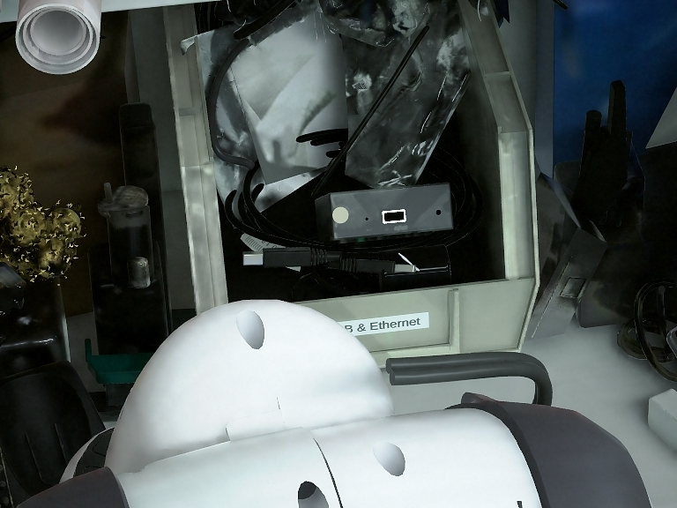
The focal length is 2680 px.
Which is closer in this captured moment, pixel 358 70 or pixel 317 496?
pixel 317 496

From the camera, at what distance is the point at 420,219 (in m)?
1.632

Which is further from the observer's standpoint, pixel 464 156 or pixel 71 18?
pixel 464 156

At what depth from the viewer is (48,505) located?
2.729ft

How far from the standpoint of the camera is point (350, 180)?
1.730m

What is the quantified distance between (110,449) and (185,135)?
0.639m

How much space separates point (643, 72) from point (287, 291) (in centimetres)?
29.5

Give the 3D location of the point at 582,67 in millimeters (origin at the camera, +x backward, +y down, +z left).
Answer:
(-1762, -123, -160)

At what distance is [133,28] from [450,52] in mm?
224

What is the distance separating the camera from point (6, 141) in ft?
5.432

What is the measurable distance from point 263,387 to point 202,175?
2.194ft

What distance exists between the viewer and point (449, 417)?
87.2 centimetres

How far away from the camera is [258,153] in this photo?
5.537 feet

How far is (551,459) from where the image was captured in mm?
844

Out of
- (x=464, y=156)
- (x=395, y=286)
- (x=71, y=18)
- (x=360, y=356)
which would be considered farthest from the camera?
(x=464, y=156)

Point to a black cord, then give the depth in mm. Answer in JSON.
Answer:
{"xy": [642, 352], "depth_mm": 1676}

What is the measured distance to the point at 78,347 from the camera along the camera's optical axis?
1.720 meters

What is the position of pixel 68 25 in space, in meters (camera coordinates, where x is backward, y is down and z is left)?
(-1.191, -0.102, 0.120)
